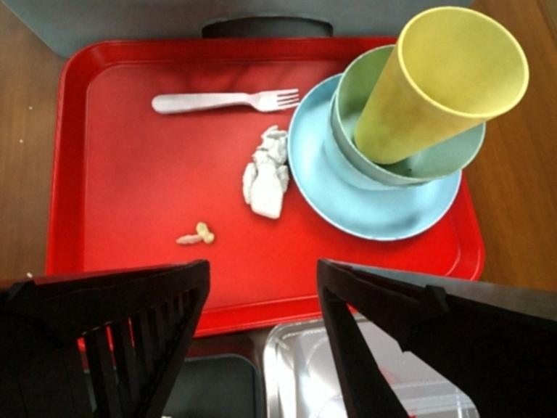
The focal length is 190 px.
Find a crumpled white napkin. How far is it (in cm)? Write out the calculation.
Location: (270, 188)
Edges: (256, 213), (278, 131)
Size in pixels = √((278 − 256)² + (213 − 131)²) = 85 px
True size ≈ 8.5 cm
Distance = focal length × true size / size in pixels = 190 × 8.5 / 85 = 19.0 cm
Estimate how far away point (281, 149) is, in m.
0.189
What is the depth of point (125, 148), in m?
0.195
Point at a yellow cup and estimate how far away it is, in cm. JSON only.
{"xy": [428, 89], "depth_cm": 15.6}
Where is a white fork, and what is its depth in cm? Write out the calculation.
Location: (167, 102)
Edges: (152, 105), (298, 99)
Size in pixels = √((298 − 152)² + (105 − 99)²) = 146 px
True size ≈ 15.8 cm
Distance = focal length × true size / size in pixels = 190 × 15.8 / 146 = 20.6 cm
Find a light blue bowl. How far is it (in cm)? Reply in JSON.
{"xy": [336, 157], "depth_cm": 17.0}
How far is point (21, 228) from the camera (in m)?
0.179
